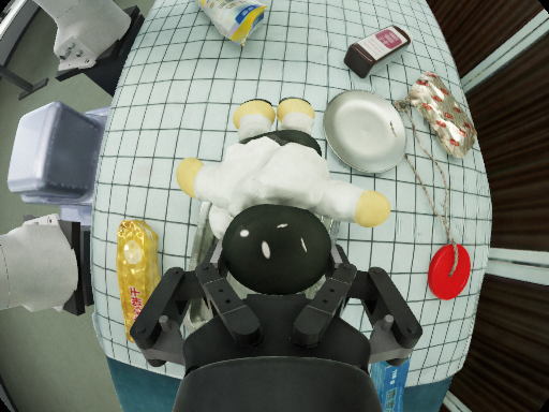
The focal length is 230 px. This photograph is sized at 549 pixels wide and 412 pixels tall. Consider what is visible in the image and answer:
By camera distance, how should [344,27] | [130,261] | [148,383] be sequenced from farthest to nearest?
1. [344,27]
2. [148,383]
3. [130,261]

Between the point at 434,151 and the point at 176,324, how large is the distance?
1.337ft

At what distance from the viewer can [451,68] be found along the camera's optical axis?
0.320 meters

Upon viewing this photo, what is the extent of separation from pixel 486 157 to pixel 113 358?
0.885 metres

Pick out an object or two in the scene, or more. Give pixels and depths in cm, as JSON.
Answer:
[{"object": "plush toy", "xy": [255, 214], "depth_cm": 14.8}, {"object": "red disc", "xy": [442, 271], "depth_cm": 28.0}, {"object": "silver package", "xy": [453, 116], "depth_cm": 27.7}, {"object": "dark bottle", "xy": [383, 44], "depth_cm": 27.5}, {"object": "plate", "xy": [366, 121], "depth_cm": 31.3}]

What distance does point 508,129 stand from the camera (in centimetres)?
29.0

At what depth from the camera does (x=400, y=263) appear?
0.977ft

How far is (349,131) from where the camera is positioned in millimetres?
312

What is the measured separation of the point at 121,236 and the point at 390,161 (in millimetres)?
385

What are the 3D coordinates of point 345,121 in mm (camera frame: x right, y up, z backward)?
(105, 124, -313)

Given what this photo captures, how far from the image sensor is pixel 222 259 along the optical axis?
0.150m

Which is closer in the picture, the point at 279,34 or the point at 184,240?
the point at 184,240

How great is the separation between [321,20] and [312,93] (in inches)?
7.25

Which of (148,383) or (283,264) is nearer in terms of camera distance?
(283,264)

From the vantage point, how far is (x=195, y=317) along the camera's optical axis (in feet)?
0.933

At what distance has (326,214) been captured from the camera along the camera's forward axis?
0.534ft

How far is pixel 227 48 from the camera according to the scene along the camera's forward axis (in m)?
0.327

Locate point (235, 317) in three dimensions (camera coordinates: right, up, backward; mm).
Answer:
(-17, -47, -89)
